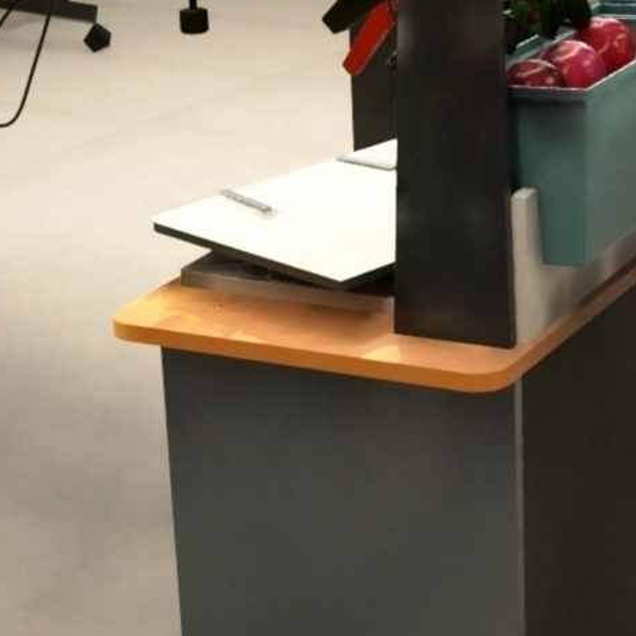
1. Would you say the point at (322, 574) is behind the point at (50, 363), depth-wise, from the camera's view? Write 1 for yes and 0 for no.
0
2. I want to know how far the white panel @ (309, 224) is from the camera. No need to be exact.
Approximately 1.6 metres
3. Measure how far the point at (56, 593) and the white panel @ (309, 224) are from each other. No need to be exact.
Approximately 1.0 metres
